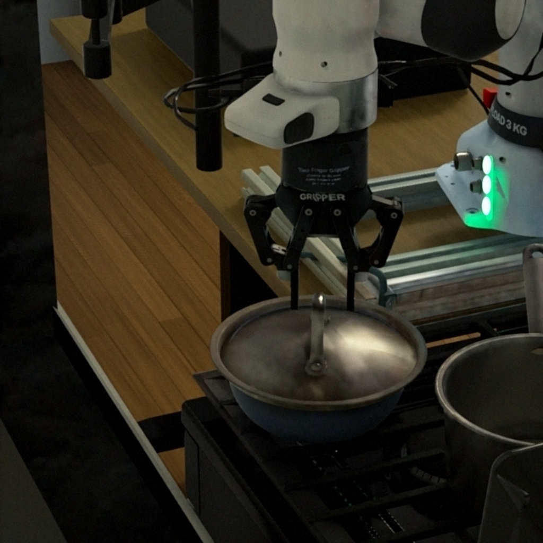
The spot at pixel <513, 471> lies at roughly 1.14 metres from the camera.
Measured from the camera, the farther of the black stove near <305, 502> and the spot at pixel <155, 30> is the spot at pixel <155, 30>.
The z-distance from the camera to the steel pan lid near <278, 360> is 1.59 metres.
In this image, the depth of the spot at pixel <145, 99> is roughly 2.61 metres.
From where the picture was taken, the spot at pixel <52, 247> is about 1.83 metres away.
